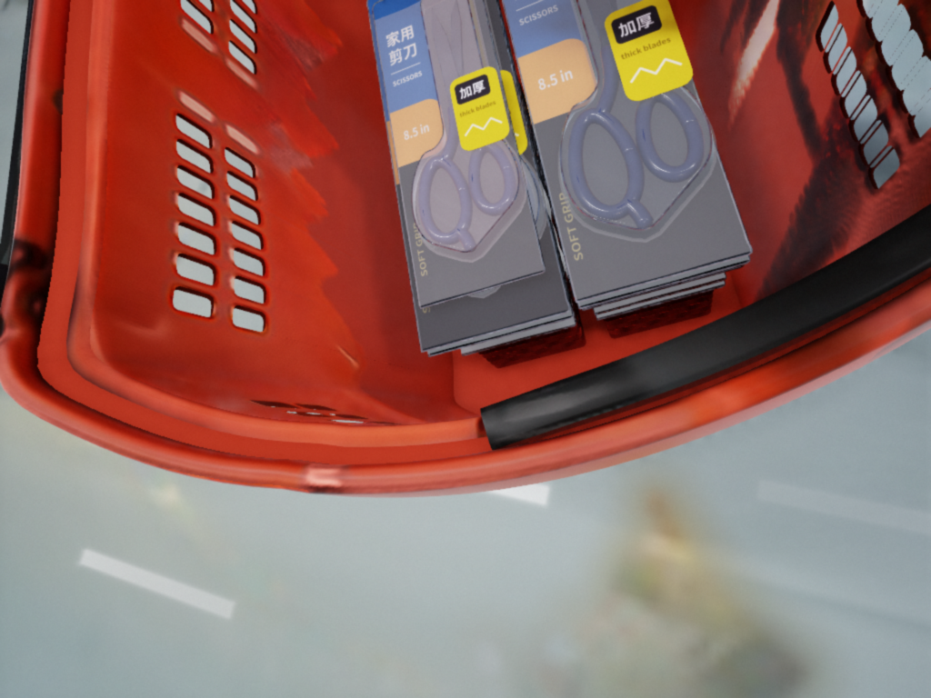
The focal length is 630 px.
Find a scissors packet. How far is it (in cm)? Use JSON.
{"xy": [588, 103], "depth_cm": 37.2}
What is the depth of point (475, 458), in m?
0.162
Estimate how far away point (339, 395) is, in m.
0.367
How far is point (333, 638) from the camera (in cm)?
57.1
